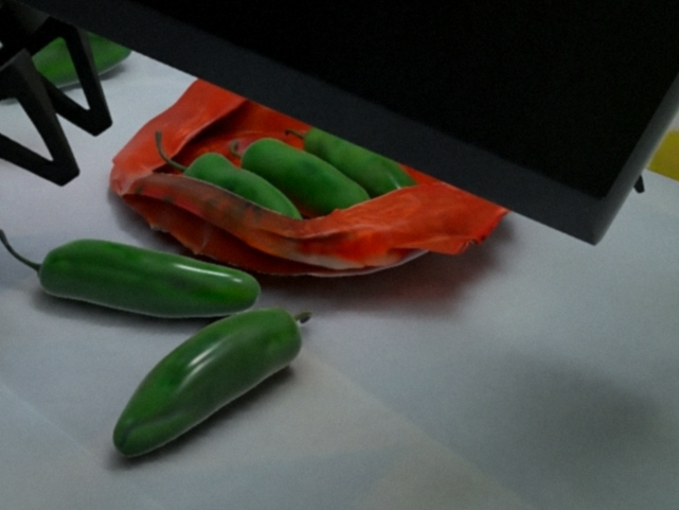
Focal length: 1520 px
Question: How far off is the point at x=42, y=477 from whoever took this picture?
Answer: 0.717 m

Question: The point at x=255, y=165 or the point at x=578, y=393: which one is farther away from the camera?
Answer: the point at x=255, y=165

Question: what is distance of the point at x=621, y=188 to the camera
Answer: 0.359 m

